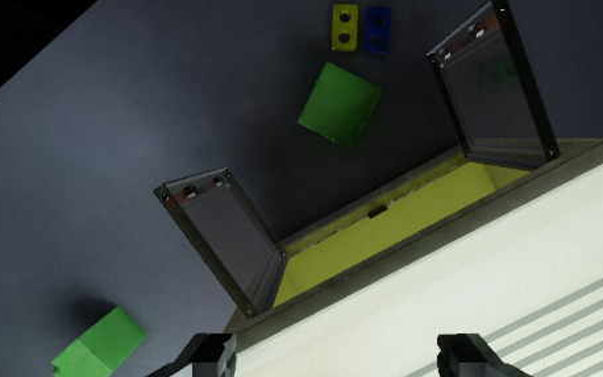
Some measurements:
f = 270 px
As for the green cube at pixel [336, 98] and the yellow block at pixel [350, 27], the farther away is the yellow block.
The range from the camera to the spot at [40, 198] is 34.5 cm.
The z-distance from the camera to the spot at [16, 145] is 33.6 cm.
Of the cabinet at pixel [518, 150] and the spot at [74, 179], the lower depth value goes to the cabinet at pixel [518, 150].
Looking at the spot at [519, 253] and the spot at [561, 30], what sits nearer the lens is the spot at [519, 253].
